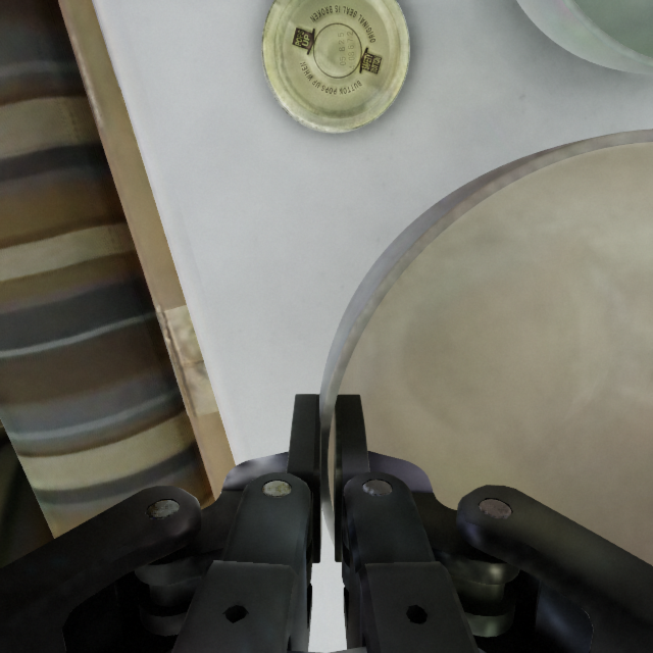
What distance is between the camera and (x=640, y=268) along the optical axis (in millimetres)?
175

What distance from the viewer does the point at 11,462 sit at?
475 mm

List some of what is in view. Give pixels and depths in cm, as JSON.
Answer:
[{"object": "round yellow disc", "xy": [354, 83], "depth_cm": 22.8}]

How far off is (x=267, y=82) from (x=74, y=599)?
0.215 meters

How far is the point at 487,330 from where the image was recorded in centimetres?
19.2

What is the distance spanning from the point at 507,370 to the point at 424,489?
11.3 centimetres

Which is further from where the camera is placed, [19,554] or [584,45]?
[19,554]

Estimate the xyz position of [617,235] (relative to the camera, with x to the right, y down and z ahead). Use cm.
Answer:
(9.7, -3.0, 17.0)

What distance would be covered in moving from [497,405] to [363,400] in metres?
0.059

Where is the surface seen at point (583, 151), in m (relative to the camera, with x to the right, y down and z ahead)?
(0.052, -0.036, 0.105)

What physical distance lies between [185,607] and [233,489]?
0.069 ft

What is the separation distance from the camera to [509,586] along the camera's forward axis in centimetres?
8.9

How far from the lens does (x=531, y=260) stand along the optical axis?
0.606 ft

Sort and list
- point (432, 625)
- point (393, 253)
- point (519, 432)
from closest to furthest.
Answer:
1. point (432, 625)
2. point (393, 253)
3. point (519, 432)

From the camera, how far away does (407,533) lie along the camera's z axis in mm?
78

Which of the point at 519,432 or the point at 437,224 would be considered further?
the point at 519,432

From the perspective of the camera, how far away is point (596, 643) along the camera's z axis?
0.069m

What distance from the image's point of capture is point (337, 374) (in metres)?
0.113
